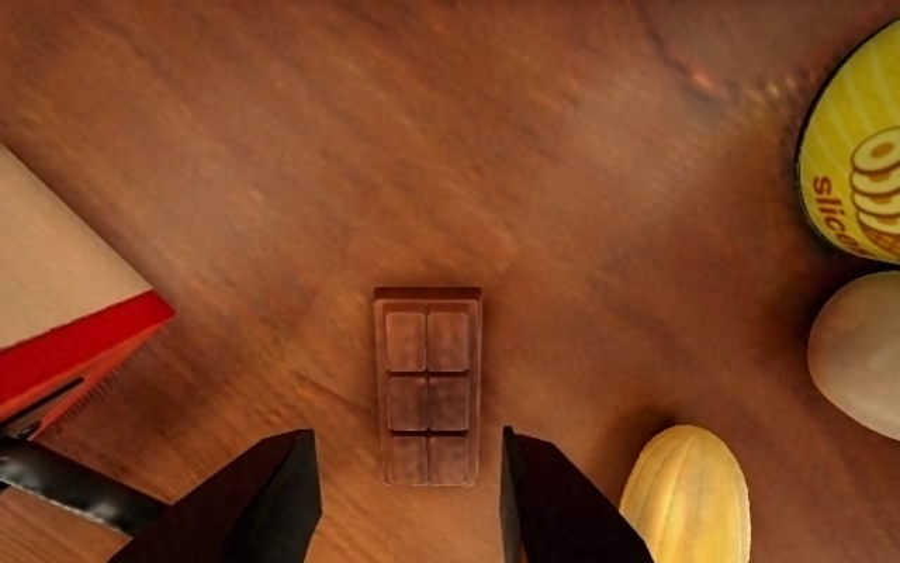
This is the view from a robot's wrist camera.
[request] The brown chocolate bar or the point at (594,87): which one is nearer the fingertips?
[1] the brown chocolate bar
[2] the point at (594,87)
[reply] [1] the brown chocolate bar
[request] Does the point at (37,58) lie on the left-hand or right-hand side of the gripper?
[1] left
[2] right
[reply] [1] left
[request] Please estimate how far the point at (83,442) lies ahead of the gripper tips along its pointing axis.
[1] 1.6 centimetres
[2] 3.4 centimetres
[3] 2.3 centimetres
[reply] [2] 3.4 centimetres
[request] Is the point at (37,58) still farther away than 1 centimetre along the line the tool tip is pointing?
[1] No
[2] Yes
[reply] [2] Yes
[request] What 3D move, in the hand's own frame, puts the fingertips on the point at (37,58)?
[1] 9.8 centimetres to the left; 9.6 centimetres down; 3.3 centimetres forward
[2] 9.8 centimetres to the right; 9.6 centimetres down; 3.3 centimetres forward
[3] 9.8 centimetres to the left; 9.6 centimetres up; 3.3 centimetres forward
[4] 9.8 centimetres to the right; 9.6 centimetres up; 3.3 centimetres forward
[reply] [3] 9.8 centimetres to the left; 9.6 centimetres up; 3.3 centimetres forward
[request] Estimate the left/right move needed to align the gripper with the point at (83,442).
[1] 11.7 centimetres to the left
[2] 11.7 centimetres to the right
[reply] [1] 11.7 centimetres to the left
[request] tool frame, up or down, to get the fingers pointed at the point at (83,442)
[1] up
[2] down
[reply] [2] down
